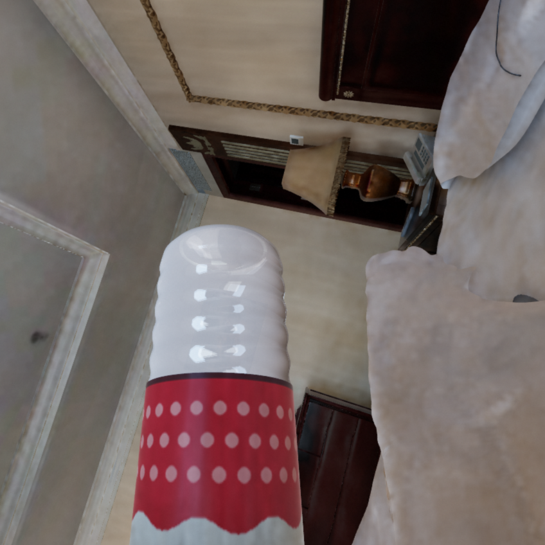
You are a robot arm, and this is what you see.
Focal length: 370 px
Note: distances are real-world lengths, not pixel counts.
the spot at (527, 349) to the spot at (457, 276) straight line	73 cm
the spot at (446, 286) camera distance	111 cm
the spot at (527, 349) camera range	47 cm
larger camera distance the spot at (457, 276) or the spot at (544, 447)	The spot at (457, 276)
